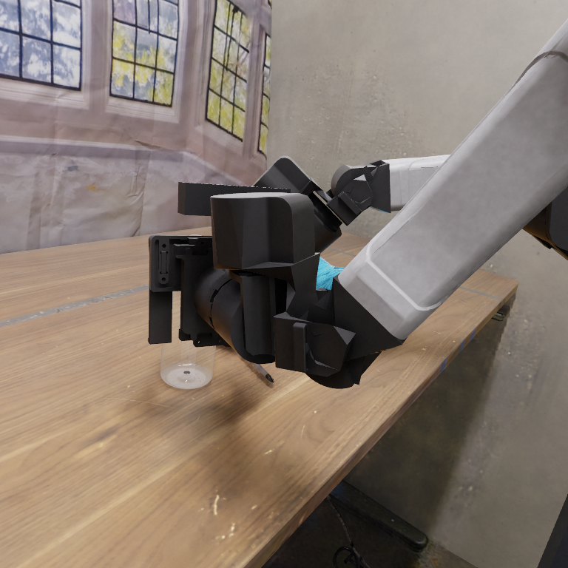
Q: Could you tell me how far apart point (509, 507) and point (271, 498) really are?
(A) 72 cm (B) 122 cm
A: B
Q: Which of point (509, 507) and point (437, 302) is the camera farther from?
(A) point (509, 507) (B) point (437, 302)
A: A
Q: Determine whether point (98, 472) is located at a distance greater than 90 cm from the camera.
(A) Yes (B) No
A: B
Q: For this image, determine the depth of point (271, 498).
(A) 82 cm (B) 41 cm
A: B
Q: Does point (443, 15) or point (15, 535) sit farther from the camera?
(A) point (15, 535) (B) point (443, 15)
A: B
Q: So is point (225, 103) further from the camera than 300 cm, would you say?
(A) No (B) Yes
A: A
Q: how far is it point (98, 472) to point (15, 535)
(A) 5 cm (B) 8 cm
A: B
